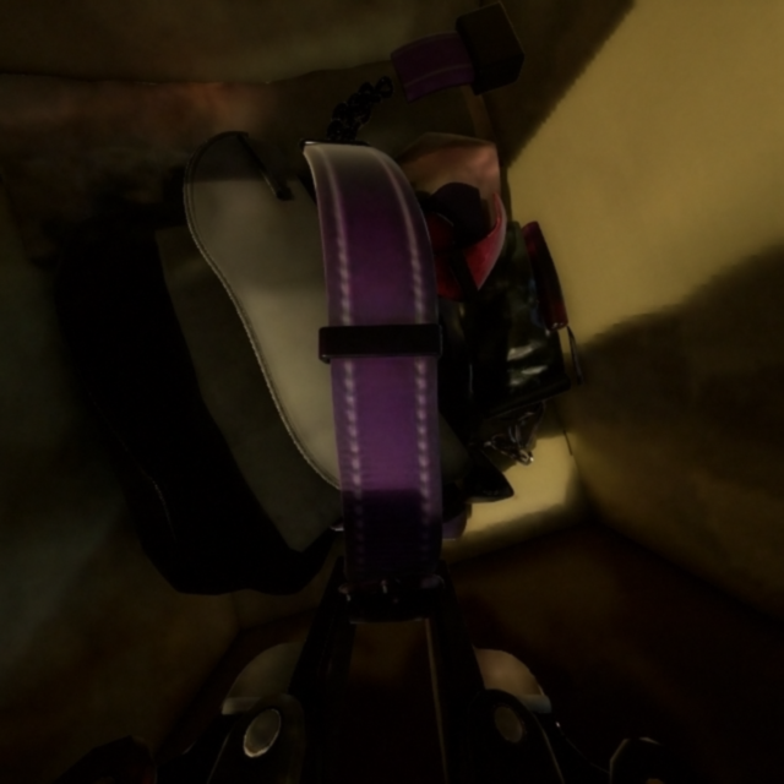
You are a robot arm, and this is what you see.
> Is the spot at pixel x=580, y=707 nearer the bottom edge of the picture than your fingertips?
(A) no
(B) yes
(B)
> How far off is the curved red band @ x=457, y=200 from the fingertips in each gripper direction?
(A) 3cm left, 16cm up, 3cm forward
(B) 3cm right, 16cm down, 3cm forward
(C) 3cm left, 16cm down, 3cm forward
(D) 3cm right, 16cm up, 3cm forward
(D)
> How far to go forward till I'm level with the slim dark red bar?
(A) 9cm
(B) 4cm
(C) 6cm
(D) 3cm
(C)
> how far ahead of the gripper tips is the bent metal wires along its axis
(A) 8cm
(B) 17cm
(A)
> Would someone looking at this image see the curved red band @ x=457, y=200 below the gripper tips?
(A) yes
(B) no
(B)
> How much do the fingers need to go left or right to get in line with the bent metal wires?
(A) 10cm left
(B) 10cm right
(B)
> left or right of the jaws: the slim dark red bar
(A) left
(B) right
(B)
